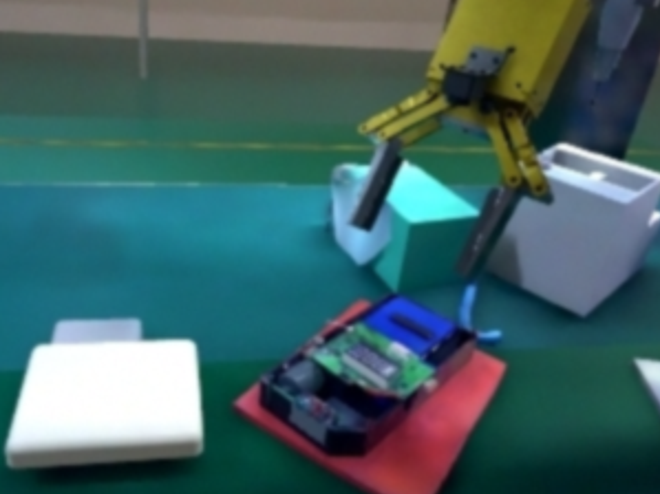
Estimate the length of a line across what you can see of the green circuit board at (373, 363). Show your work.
Real span ~ 8.2 cm
Edges: (333, 339), (416, 389)
Span in pixels = sqrt((416 - 333)**2 + (389 - 339)**2) = 97 px
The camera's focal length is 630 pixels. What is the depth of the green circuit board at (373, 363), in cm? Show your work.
Depth = focal length * real span / span in pixels = 630 * 8.2 / 97 = 53.3 cm
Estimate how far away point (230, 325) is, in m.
0.639
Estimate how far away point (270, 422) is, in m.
0.514
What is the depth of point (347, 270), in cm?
75.3
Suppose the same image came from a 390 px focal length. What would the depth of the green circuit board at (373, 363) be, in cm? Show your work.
Depth = focal length * real span / span in pixels = 390 * 8.2 / 97 = 33.0 cm
